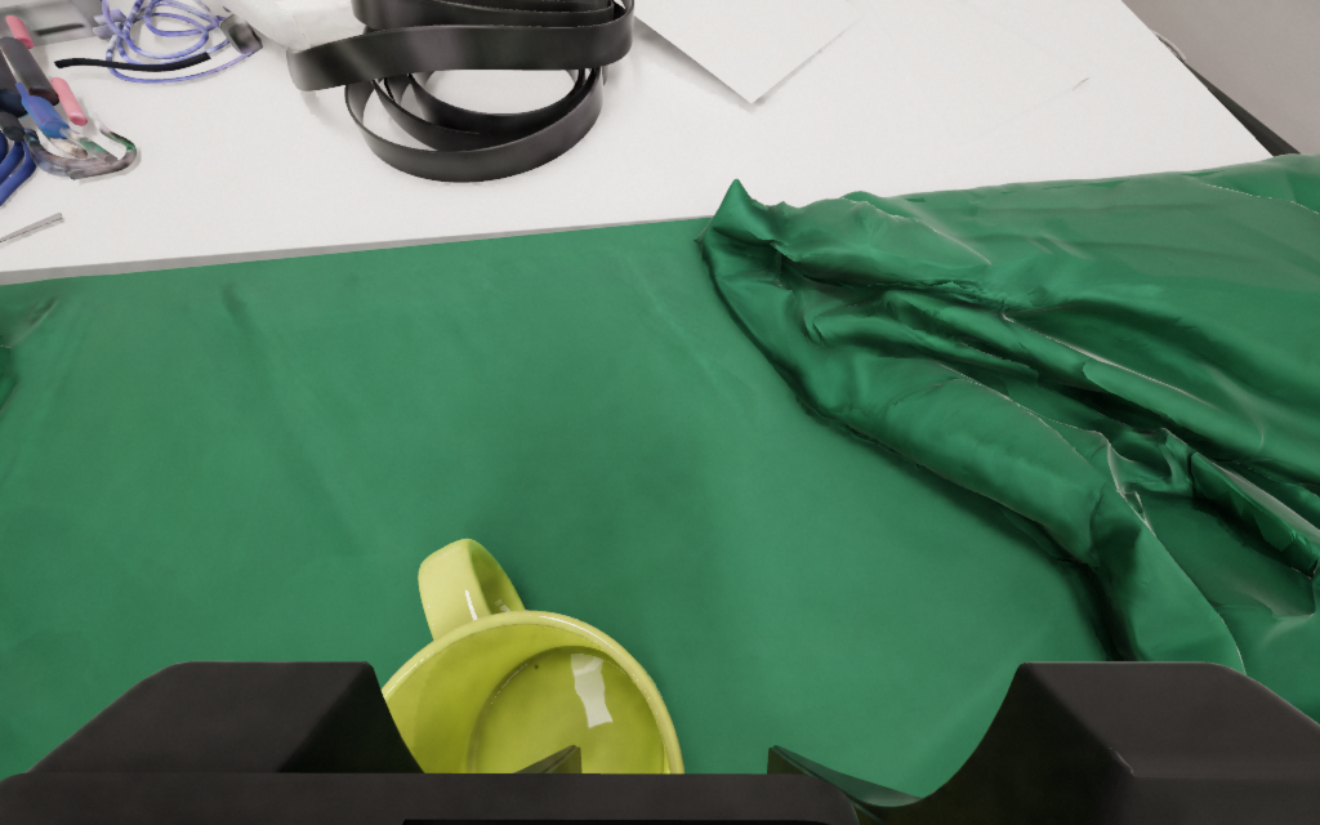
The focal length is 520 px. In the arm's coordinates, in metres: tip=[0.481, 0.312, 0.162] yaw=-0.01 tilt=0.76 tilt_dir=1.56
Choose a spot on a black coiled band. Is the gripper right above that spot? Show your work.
Black coiled band: pixel (463, 35)
Going straight down, the gripper lands at: (669, 731)
Error right in the image: about -0.136 m
Error up in the image: about 0.397 m
Image right, in the arm's axes = (cos(yaw), sin(yaw)) = (cos(-0.01), sin(-0.01)) = (1.000, -0.010)
Image up, in the arm's axes = (-sin(yaw), cos(yaw)) = (0.010, 1.000)
Move = error right * image right + error up * image up = -0.136 * (1.000, -0.010) + 0.397 * (0.010, 1.000) = (-0.132, 0.398) m
New position = tip + move = (0.481, 0.312) + (-0.132, 0.398) = (0.349, 0.710) m
Distance to move = sqrt((-0.132)^2 + 0.398^2) = 0.419 m
Lined up (within 0.02 m)? 0.419 >= 0.02, so no
